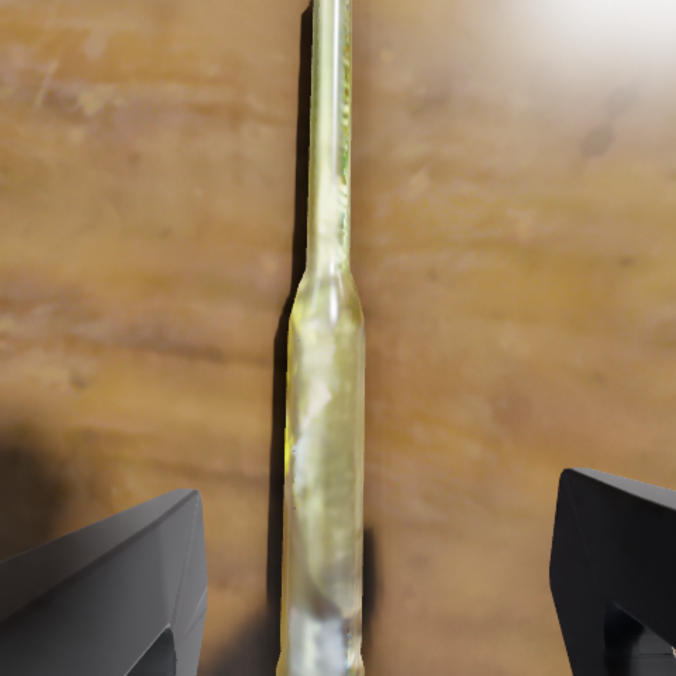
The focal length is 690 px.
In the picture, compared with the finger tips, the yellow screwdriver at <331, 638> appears lower.
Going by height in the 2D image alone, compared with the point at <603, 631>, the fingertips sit higher.
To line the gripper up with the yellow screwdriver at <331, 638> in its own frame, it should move 0.2 in left and 1.4 in down.
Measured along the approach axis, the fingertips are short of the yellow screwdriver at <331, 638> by 0.9 in.
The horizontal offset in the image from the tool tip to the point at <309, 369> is 0.3 in left.
